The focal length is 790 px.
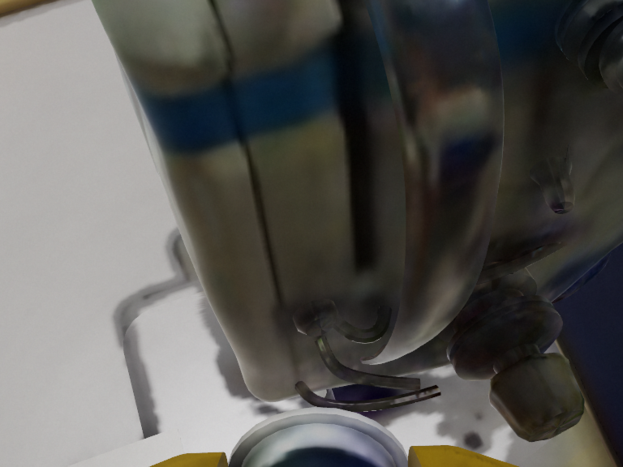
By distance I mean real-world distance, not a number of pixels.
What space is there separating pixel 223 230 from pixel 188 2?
0.046m

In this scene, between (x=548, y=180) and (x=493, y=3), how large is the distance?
1.62 inches

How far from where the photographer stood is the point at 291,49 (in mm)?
118

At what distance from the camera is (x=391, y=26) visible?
90 mm

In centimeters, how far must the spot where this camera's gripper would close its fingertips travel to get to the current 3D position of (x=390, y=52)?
5.1

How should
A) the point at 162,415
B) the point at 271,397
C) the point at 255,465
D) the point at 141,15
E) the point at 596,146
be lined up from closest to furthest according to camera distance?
the point at 255,465 < the point at 141,15 < the point at 596,146 < the point at 271,397 < the point at 162,415

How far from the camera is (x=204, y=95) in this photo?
11.9 cm

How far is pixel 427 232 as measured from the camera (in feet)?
0.344

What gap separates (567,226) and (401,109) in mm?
96

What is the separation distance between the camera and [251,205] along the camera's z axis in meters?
0.142

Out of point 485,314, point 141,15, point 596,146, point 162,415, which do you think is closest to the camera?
point 141,15

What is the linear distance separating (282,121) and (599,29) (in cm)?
5.0

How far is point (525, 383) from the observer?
172mm

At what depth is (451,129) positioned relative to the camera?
0.094 metres

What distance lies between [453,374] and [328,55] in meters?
0.231

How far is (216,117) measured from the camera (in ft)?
0.407

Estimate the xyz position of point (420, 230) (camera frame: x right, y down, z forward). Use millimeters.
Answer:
(14, 0, 104)

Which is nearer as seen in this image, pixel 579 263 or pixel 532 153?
pixel 532 153

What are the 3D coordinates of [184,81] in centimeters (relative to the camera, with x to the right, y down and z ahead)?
(-1.9, -2.2, 11.5)

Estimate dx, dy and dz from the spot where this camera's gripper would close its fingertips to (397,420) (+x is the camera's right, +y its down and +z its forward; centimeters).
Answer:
(3.3, 4.6, 22.6)

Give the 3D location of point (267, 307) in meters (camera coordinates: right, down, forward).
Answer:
(-0.009, 0.016, 0.169)

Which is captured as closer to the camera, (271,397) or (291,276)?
(291,276)

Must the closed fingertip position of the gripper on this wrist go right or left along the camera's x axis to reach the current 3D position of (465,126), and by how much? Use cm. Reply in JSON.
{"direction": "right", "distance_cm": 1.7}

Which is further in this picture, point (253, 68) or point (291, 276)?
point (291, 276)

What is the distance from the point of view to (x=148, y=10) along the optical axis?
0.361ft

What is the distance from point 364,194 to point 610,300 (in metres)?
0.217

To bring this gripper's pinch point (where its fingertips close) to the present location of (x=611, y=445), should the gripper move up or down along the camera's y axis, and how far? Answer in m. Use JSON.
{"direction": "down", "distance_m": 0.049}
